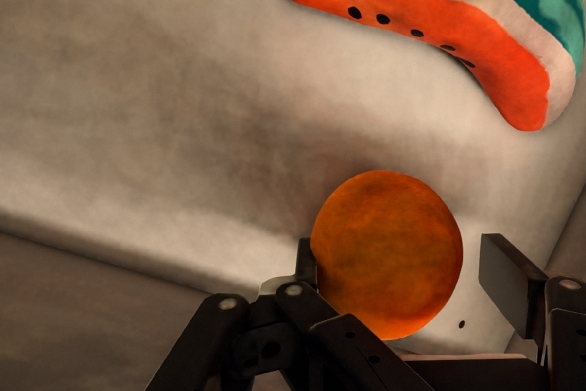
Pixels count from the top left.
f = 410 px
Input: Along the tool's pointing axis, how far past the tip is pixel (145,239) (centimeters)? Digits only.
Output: 2.6
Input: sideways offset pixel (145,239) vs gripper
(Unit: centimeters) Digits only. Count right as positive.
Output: -11.3
